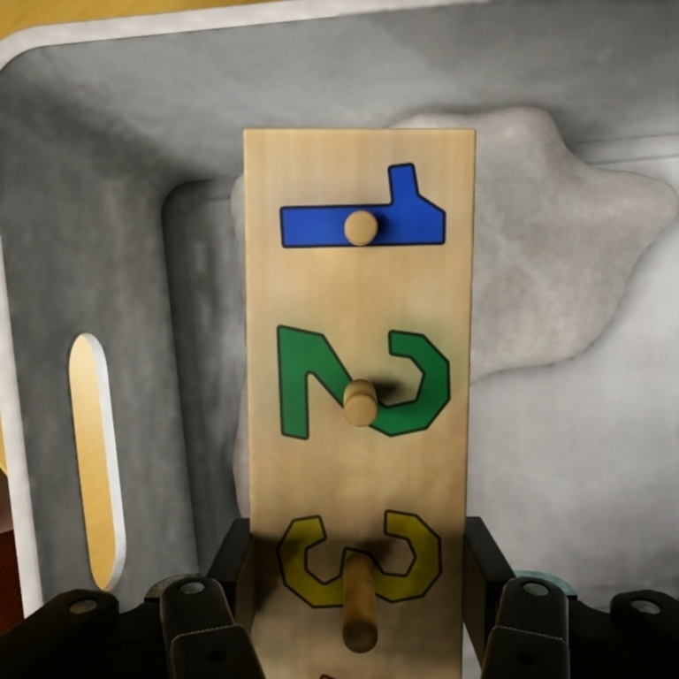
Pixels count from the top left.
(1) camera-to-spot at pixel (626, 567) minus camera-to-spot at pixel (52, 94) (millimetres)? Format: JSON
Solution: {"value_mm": 135}
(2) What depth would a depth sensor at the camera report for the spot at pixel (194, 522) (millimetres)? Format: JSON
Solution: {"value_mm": 346}
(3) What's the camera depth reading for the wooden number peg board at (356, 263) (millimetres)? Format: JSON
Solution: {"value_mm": 140}
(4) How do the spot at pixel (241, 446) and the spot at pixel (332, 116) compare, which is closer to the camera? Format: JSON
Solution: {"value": "spot at pixel (332, 116)"}
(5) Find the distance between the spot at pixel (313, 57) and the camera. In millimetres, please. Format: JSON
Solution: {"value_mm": 210}
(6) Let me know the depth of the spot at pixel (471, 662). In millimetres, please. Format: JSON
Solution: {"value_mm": 309}
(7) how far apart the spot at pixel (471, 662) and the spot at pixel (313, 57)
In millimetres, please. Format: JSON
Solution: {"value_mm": 294}
